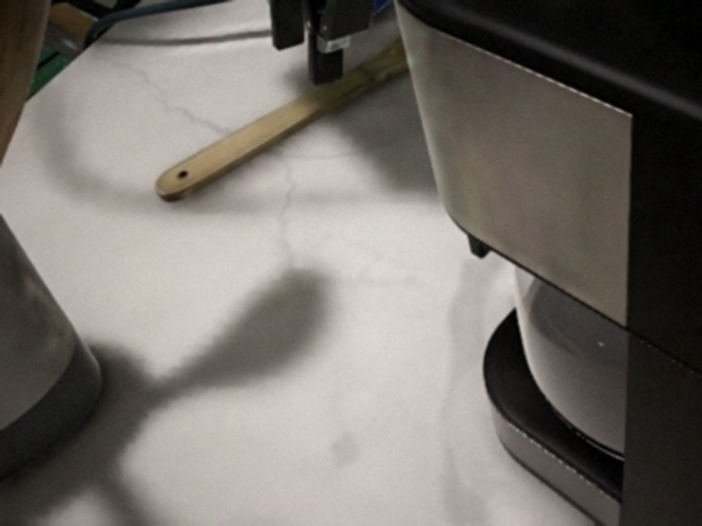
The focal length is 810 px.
(1) please estimate depth for the slotted wooden spoon at pixel column 176, row 185
Solution: 53.2 cm.
(2) Please report the distance between the lens and the surface at column 490, row 467.
Solution: 37.7 cm.
(3) In this picture, how far from the camera is the surface at column 262, row 330?
Solution: 45.4 cm.
